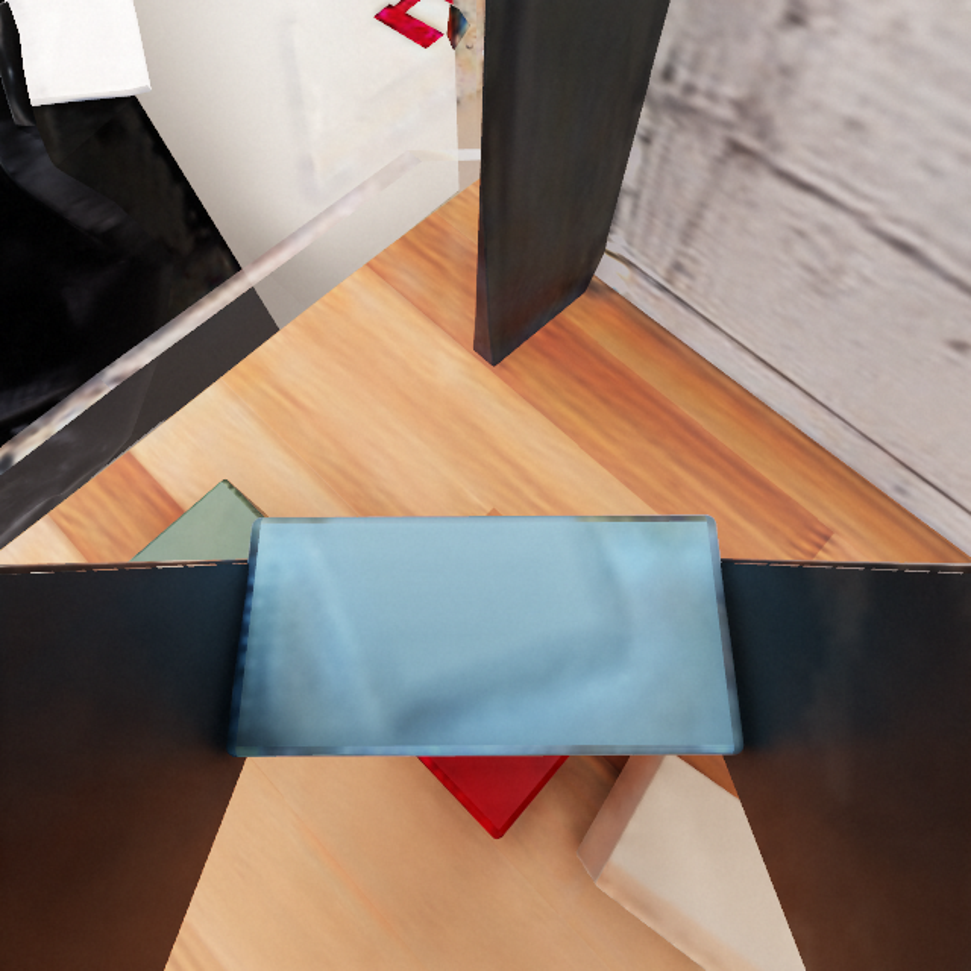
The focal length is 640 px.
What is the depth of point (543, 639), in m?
0.08
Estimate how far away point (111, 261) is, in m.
0.31
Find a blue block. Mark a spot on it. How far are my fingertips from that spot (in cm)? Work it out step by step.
Where the fingertips would meet: at (477, 585), depth ≈ 9.6 cm
Blue block: at (422, 631), depth ≈ 7.7 cm
Forward = object depth − fingertip depth = 7.7 − 9.6 = -1.9 cm
Right of the fingertips ≈ -0.6 cm
Down from the fingertips ≈ 0.2 cm
Straight-line distance = √(forward² + right² + down²) = √((-1.9)² + (-0.6)² + 0.2²) = 2.0 cm
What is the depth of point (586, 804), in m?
0.15
